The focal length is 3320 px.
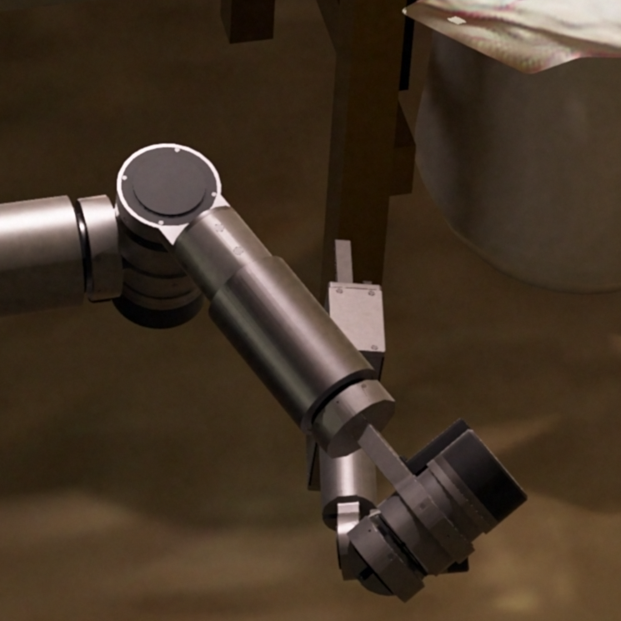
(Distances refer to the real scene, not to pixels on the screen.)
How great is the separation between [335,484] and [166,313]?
21.3 centimetres

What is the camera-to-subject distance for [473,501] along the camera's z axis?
2.232 metres

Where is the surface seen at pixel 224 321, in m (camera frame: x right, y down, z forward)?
(-0.060, 0.008, 2.325)

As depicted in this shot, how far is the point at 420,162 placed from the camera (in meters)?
3.826

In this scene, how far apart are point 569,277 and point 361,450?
1.168m

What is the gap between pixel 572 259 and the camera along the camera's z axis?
3698 millimetres

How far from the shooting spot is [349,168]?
11.665 ft

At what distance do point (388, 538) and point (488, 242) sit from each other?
5.000ft

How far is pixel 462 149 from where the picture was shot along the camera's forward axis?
12.094ft

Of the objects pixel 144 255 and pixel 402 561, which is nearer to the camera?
pixel 402 561

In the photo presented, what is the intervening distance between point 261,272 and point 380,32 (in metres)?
1.143

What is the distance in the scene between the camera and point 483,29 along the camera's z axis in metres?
3.231

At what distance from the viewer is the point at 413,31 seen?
397.7 centimetres

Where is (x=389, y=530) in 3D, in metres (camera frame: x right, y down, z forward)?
(0.054, 0.151, 2.272)

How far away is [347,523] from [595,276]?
4.071 feet

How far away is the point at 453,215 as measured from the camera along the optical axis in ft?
12.334

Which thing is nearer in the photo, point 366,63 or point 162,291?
point 162,291

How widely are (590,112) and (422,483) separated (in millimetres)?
1342

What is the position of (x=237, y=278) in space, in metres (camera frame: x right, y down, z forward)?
(-0.051, -0.022, 2.318)

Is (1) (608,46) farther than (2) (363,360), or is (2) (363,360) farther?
(1) (608,46)

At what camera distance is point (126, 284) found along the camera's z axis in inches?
96.13

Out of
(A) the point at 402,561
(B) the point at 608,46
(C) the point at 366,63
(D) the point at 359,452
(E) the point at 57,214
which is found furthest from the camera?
(C) the point at 366,63

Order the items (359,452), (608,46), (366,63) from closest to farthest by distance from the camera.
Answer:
(359,452), (608,46), (366,63)
